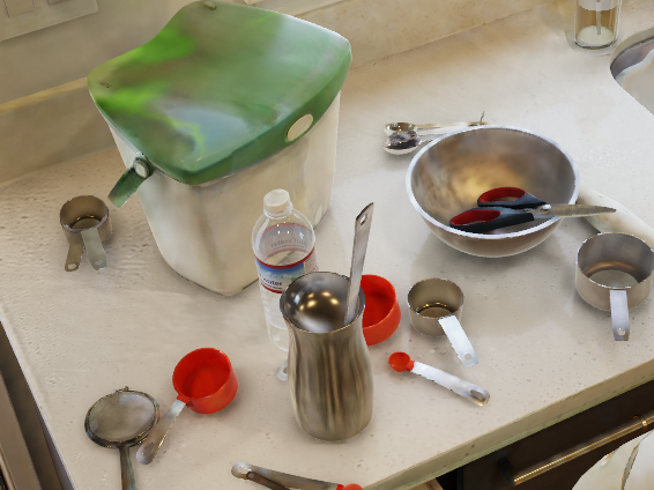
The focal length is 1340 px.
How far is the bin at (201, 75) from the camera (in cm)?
149.7
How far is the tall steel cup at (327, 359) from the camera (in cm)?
129.2
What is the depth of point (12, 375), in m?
1.875
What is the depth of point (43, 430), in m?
1.925
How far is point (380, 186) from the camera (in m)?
1.622
